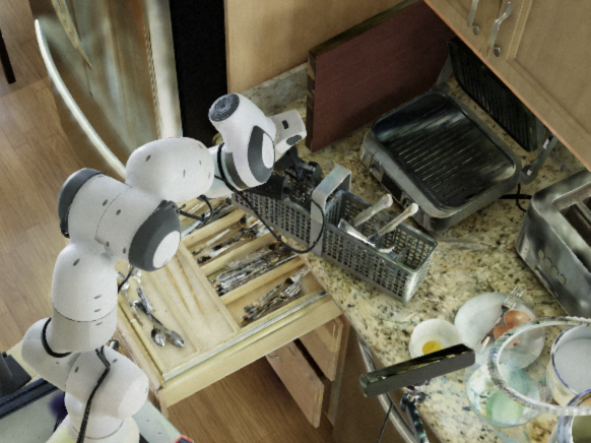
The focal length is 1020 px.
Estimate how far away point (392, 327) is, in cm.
219.2
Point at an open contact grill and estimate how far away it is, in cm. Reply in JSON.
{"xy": [431, 133], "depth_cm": 233.5}
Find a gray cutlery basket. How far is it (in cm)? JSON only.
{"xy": [343, 181], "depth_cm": 217.8}
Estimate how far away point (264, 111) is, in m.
2.483
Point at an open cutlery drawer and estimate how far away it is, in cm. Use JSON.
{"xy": [227, 337], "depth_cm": 229.2}
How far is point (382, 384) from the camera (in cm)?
176.3
